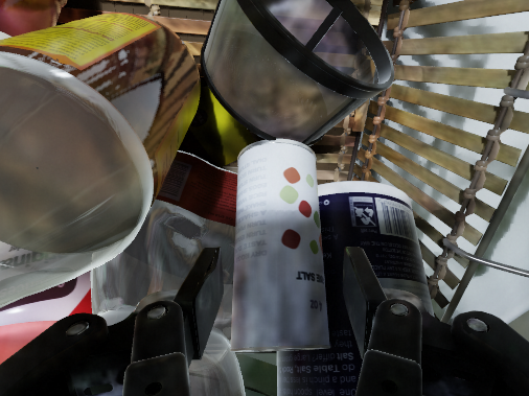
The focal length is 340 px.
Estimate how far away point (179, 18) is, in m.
0.196
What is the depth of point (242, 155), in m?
0.168
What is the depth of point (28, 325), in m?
0.150
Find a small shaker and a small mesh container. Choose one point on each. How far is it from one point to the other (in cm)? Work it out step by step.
Small shaker: pixel (284, 300), depth ≈ 12.8 cm
Small mesh container: pixel (281, 60), depth ≈ 12.8 cm
Gap in the image plane ≈ 9.0 cm
Depth gap = 12.8 − 12.8 = 0.0 cm
Distance = √(gap in the image plane² + depth gap²) = √(9.0² + 0.0²) = 9.0 cm
